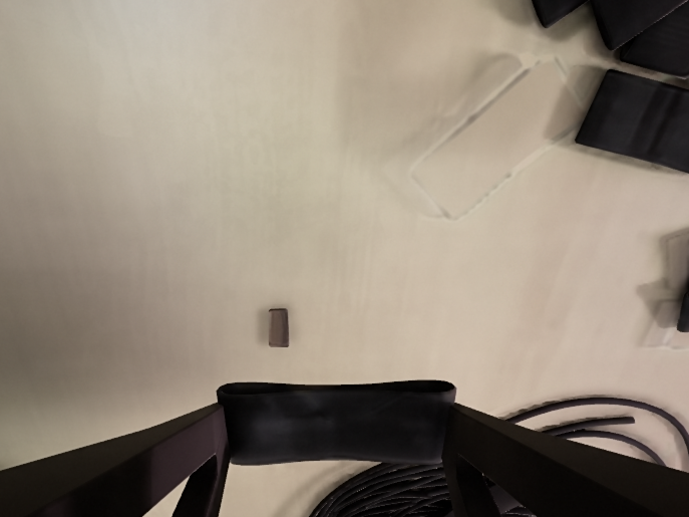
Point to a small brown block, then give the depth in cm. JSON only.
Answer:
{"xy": [279, 337], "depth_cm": 19.5}

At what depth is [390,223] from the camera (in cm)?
17.5

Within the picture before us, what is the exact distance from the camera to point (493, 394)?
218 mm

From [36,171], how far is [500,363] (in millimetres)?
211

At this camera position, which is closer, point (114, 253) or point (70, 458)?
point (70, 458)

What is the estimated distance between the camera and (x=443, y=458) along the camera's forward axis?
0.112m

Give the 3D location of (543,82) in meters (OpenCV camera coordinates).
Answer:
(0.067, -0.060, 0.153)

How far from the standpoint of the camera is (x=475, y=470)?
0.334 ft

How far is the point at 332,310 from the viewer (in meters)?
0.193

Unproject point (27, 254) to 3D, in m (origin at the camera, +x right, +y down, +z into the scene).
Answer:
(-0.130, -0.002, 0.176)

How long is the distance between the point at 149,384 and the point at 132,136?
11.9cm

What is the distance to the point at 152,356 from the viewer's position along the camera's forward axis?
0.201 metres

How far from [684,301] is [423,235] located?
112mm

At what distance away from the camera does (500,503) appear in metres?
0.239

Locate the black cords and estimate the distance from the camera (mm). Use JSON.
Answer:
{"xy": [312, 514], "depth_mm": 244}

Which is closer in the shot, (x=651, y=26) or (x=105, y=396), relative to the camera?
(x=651, y=26)

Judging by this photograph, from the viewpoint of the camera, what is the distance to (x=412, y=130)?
15.8 centimetres

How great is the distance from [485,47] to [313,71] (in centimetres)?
5.7

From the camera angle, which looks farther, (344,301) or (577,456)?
(344,301)
